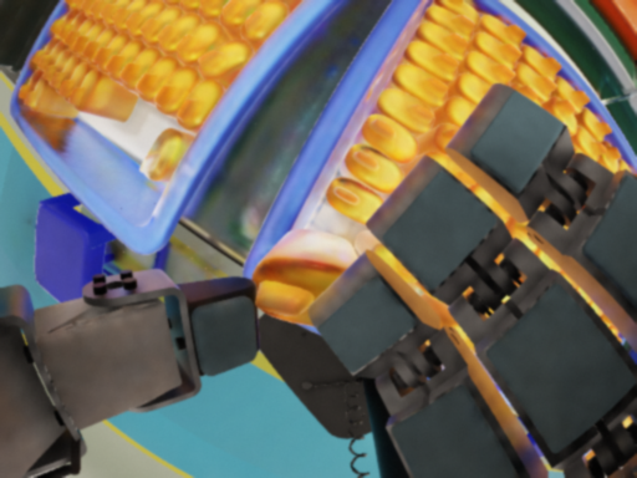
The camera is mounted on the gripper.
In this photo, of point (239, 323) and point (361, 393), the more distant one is point (361, 393).
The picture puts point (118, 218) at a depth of 178 mm.
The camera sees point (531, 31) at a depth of 140 mm.
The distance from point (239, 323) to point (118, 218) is 174 mm.
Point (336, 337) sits 69 mm from the camera.
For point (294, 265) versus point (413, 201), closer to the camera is point (413, 201).
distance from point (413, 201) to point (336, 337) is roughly 39 mm
